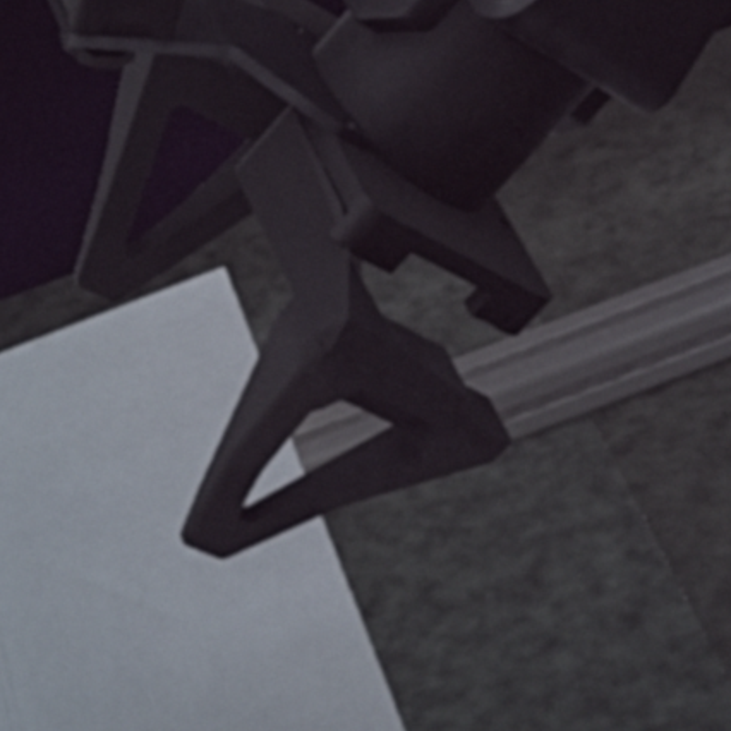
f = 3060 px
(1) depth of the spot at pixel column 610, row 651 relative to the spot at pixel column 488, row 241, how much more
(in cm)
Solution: 98.8cm.
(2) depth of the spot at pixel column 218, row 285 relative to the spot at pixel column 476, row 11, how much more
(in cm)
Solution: 33.1cm.
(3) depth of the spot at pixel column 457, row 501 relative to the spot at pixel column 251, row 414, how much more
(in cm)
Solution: 115.1cm.
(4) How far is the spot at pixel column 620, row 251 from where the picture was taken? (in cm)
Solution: 201.8cm.
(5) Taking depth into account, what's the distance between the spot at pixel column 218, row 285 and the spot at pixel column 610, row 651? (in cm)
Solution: 73.2cm.
